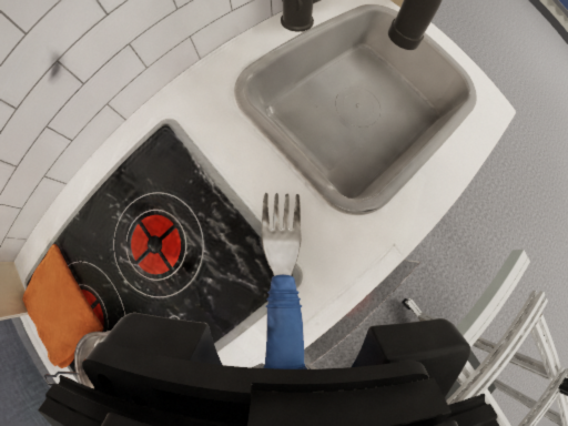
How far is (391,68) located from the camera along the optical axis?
30.2 centimetres

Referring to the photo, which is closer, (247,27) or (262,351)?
(262,351)

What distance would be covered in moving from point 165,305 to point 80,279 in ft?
0.34

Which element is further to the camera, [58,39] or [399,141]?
[399,141]

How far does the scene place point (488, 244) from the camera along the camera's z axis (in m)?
0.83

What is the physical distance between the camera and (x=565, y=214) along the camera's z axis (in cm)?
84.4

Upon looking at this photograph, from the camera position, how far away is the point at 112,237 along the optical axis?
20.7cm

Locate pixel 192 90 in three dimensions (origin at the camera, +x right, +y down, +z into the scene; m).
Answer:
(-0.090, -0.121, 0.230)

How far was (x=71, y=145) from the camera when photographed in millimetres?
191

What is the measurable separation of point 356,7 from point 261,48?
0.442ft

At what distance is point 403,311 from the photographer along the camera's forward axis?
810 mm

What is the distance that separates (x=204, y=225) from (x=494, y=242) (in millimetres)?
1122

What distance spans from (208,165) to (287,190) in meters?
0.07

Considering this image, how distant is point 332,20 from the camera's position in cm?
23.6

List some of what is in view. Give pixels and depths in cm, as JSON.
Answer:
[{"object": "orange cloth", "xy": [66, 304], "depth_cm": 19.1}, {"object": "blue handled fork", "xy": [284, 317], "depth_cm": 13.8}]

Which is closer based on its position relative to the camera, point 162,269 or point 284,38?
point 162,269

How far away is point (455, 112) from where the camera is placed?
22.2 centimetres

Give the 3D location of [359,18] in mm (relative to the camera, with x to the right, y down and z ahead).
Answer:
(91, -233, 247)
